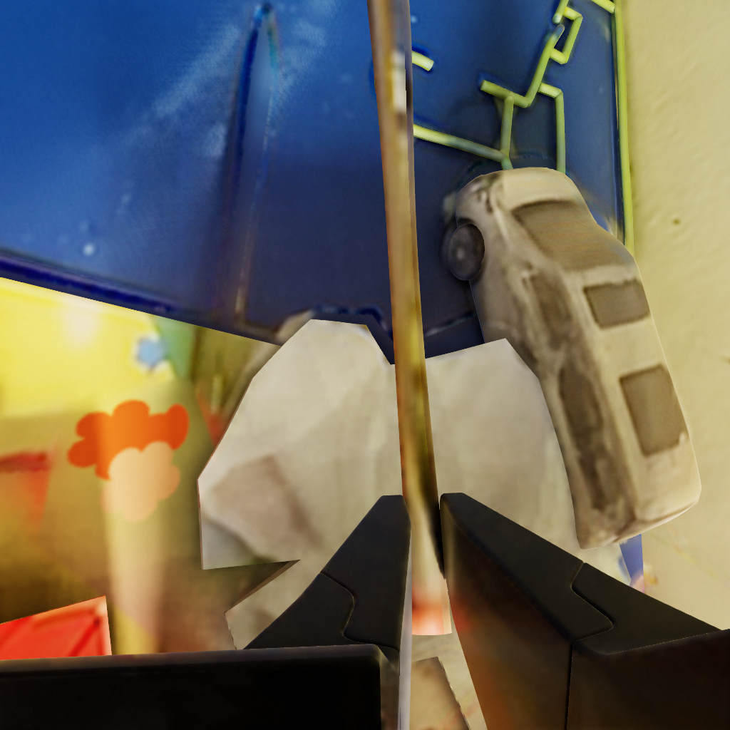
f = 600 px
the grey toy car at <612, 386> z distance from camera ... 239 mm
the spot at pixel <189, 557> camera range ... 208 mm
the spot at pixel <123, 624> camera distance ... 195 mm
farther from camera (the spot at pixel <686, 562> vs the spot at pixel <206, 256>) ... the spot at pixel <686, 562>
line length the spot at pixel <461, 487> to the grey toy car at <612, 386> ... 73 mm
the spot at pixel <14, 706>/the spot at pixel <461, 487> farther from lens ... the spot at pixel <461, 487>
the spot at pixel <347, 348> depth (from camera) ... 243 mm
